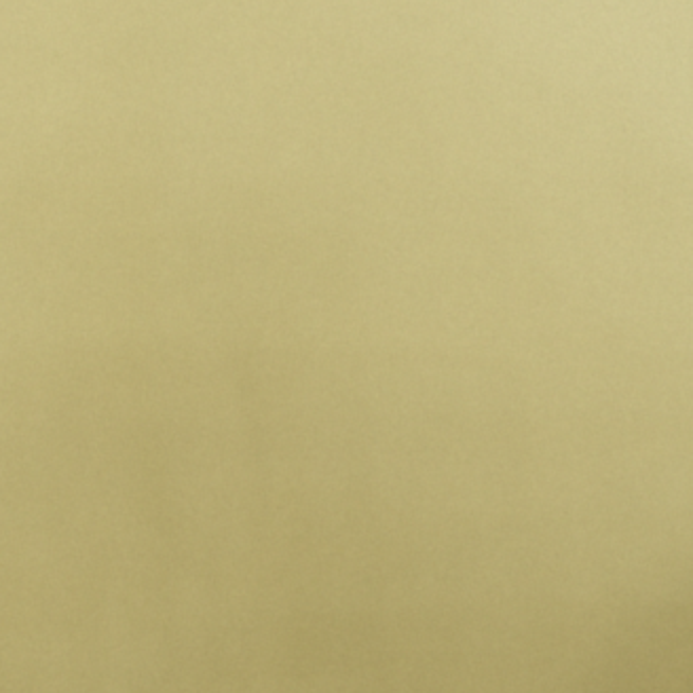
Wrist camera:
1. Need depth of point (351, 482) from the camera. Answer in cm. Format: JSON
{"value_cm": 3.7}
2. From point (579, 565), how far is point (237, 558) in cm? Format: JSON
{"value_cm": 1.3}
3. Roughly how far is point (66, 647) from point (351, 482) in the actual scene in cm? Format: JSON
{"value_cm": 1.2}
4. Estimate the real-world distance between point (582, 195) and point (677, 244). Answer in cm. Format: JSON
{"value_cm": 0.4}
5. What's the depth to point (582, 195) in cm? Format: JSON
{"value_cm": 3.9}
